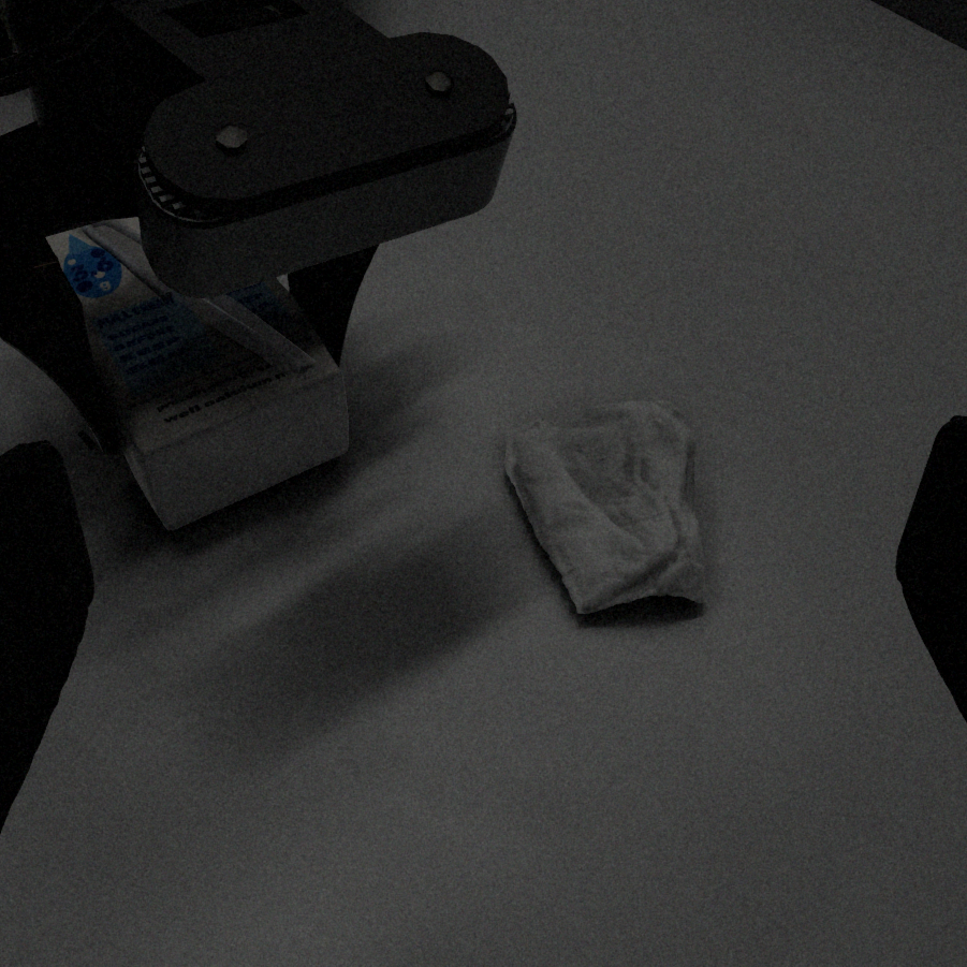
Straight-line range from the fingertips to the spot at (659, 641): 20.4 centimeters.
Straight-line range from the fingertips to the spot at (515, 696): 18.9 centimeters.
